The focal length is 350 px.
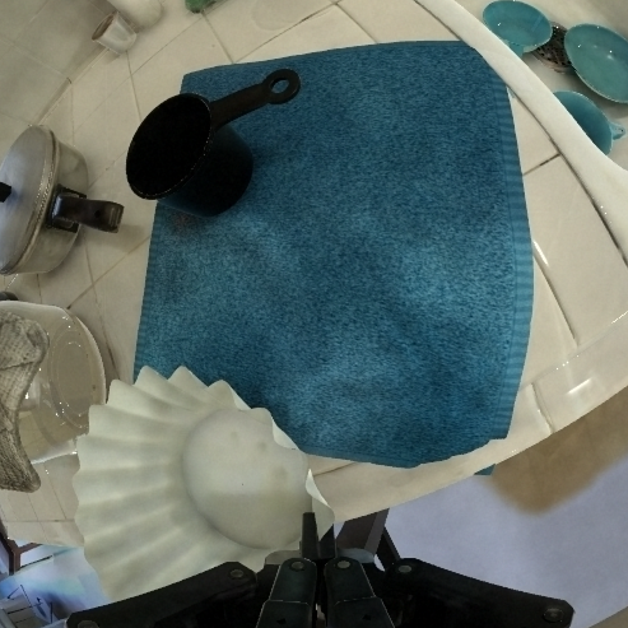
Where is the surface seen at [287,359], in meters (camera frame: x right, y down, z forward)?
(-0.017, 0.030, 0.230)

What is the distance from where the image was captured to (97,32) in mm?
279

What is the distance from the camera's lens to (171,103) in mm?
201

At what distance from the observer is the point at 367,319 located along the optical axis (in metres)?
0.215

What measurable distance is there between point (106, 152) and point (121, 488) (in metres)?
0.329

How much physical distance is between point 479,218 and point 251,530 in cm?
23.1

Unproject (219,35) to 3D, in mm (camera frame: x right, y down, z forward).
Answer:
(-94, -276, 267)

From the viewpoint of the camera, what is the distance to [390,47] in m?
0.212

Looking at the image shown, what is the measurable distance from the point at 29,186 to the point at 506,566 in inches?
62.43

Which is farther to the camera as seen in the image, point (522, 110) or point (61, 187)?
point (61, 187)

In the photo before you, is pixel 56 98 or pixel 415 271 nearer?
pixel 415 271

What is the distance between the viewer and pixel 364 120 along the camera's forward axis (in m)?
0.217

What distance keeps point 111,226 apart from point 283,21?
9.37 inches

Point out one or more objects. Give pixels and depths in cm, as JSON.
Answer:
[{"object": "black measuring cup", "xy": [190, 161], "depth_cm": 25.8}, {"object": "oval teal dish", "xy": [600, 45], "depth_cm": 28.2}]

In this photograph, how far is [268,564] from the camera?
9.8 centimetres

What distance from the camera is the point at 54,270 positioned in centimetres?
33.0

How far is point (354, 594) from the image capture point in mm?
77
